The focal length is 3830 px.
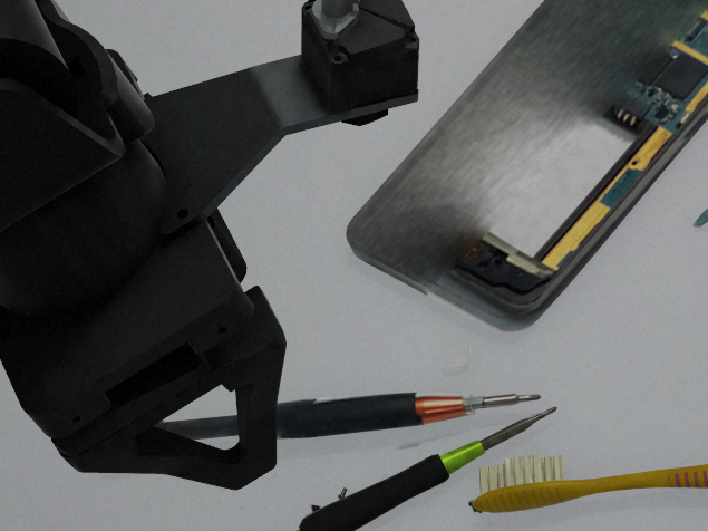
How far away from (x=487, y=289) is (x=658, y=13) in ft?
0.379

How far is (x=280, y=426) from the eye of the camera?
1.188m

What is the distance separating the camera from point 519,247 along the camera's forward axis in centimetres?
120.9

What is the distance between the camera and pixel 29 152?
3.109 ft

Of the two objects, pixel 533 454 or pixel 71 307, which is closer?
pixel 71 307

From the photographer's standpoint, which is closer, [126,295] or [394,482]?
[126,295]

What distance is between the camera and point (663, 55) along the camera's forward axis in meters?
1.237

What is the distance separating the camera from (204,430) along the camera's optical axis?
3.926 feet

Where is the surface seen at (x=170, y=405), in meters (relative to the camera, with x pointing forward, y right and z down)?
(1.018, -0.049, 0.037)

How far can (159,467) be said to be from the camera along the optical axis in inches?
41.46

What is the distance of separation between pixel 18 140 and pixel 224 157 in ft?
0.280

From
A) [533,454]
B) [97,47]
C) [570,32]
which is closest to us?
[97,47]

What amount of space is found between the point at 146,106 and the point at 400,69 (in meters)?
0.068

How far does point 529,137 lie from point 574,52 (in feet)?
0.117

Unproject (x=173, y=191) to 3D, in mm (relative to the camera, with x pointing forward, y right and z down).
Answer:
(1014, -48, -20)

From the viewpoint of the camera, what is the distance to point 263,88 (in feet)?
3.353

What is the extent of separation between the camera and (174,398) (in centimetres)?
101.6

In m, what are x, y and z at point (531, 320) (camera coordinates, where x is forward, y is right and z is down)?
(1.193, 0.055, 0.017)

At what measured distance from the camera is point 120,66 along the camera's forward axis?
1051 mm

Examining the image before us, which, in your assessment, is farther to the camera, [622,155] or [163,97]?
[622,155]

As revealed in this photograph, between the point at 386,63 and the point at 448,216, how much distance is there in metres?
0.220

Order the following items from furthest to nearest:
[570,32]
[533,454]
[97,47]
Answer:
1. [570,32]
2. [533,454]
3. [97,47]
